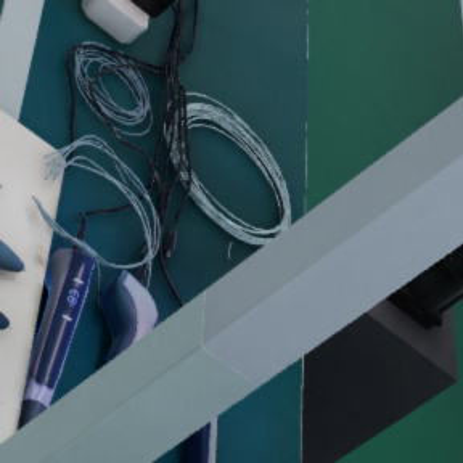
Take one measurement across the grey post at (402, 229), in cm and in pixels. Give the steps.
Actual span ~ 5.6 cm
Edge pixels: (361, 172), (429, 267)
Apparent span = sqrt((429 - 361)**2 + (267 - 172)**2) = 117 px
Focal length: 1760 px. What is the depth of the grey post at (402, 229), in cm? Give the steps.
Distance = focal length * actual span / apparent span = 1760 * 5.6 / 117 = 84.2 cm
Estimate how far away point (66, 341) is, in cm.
122.2
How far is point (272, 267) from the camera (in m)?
0.85
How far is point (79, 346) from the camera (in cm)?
128.3
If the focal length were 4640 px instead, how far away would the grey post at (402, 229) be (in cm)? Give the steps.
Distance = focal length * actual span / apparent span = 4640 * 5.6 / 117 = 222.1 cm
